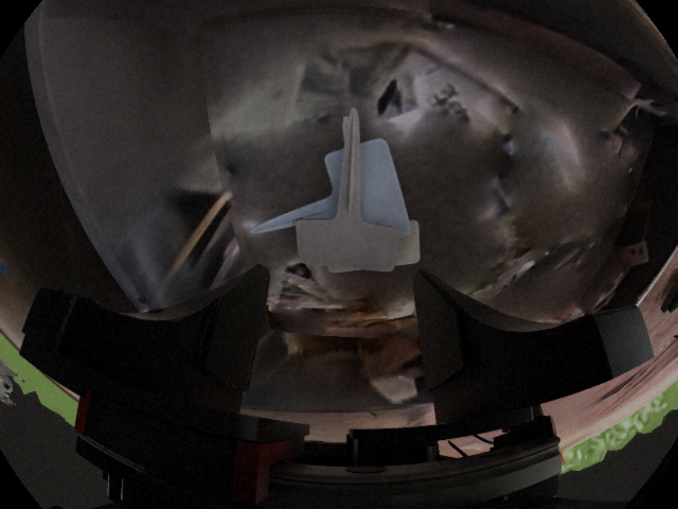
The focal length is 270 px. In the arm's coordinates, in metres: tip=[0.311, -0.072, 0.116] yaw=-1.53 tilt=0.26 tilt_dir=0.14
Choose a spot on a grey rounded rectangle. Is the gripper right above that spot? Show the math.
Grey rounded rectangle: pixel (339, 239)
Where the gripper would land: (342, 237)
Error right in the image ≈ -0.002 m
Error up in the image ≈ -0.002 m
Image right, in the arm's axes = (cos(yaw), sin(yaw)) = (cos(-1.53), sin(-1.53)) = (0.041, -0.999)
Image up, in the arm's axes = (-sin(yaw), cos(yaw)) = (0.999, 0.041)
Move = error right * image right + error up * image up = -0.002 * (0.041, -0.999) + (-0.002) * (0.999, 0.041) = (-0.002, 0.002) m
Goal = tip + move = (0.311, -0.072) + (-0.002, 0.002) = (0.309, -0.070) m
Length of the move = sqrt((-0.002)^2 + 0.002^2) = 0.003 m
Lined up (within 0.02 m)? 0.003 < 0.02, so yes
